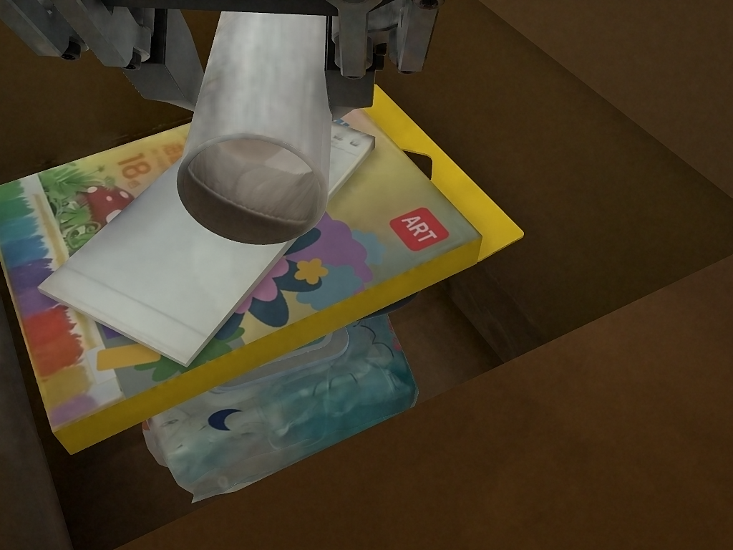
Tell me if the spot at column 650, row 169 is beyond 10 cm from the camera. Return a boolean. true
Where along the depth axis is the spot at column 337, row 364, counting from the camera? 27.9 cm
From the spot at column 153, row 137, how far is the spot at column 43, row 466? 16.2 cm
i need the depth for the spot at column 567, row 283 29.4 cm
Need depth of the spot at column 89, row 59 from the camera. 35.1 cm
